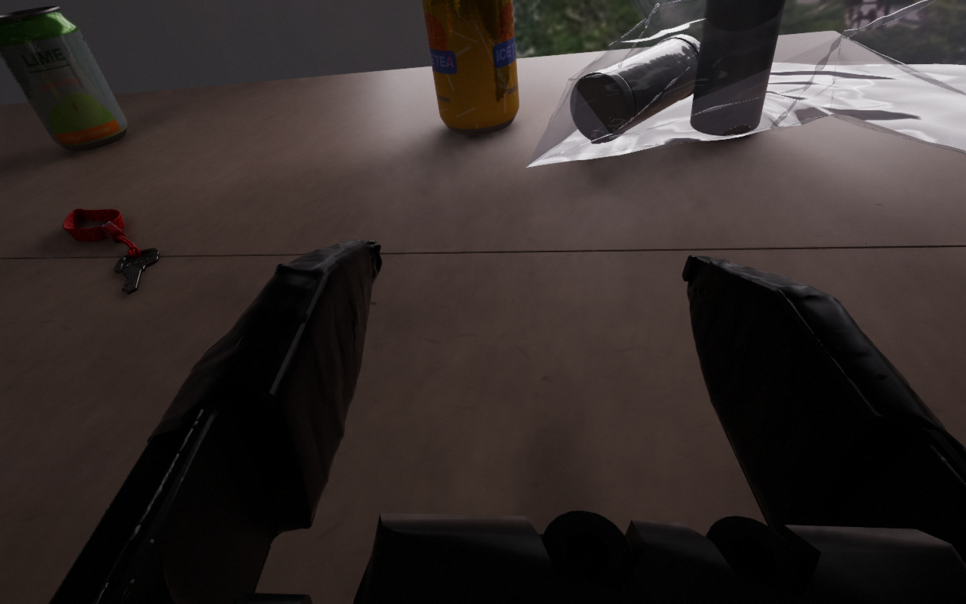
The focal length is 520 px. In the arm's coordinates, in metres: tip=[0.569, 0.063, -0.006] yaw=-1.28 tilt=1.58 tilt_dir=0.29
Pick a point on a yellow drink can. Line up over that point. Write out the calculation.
Yellow drink can: pixel (488, 47)
Where the gripper would land: (547, 492)
Offset right in the image: about -0.010 m
Offset up in the image: about 0.314 m
Image right, in the arm's axes = (cos(yaw), sin(yaw)) = (cos(-1.28), sin(-1.28)) = (0.287, -0.958)
Image up, in the arm's axes = (-sin(yaw), cos(yaw)) = (0.958, 0.287)
Move = offset right * image right + offset up * image up = -0.010 * (0.287, -0.958) + 0.314 * (0.958, 0.287) = (0.298, 0.100) m
Goal = tip + move = (0.569, 0.063) + (0.298, 0.100) = (0.867, 0.163) m
Length of the move = sqrt(0.298^2 + 0.100^2) = 0.314 m
Lined up before moving (within 0.02 m)? 0.314 >= 0.02, so no
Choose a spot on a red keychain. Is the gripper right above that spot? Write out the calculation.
Red keychain: pixel (132, 280)
Where the gripper would land: (547, 492)
Offset right in the image: about -0.217 m
Offset up in the image: about 0.144 m
Image right, in the arm's axes = (cos(yaw), sin(yaw)) = (cos(-1.28), sin(-1.28)) = (0.287, -0.958)
Image up, in the arm's axes = (-sin(yaw), cos(yaw)) = (0.958, 0.287)
Move = offset right * image right + offset up * image up = -0.217 * (0.287, -0.958) + 0.144 * (0.958, 0.287) = (0.076, 0.249) m
Goal = tip + move = (0.569, 0.063) + (0.076, 0.249) = (0.645, 0.312) m
Length of the move = sqrt(0.076^2 + 0.249^2) = 0.260 m
Lined up (within 0.02 m)? 0.260 >= 0.02, so no
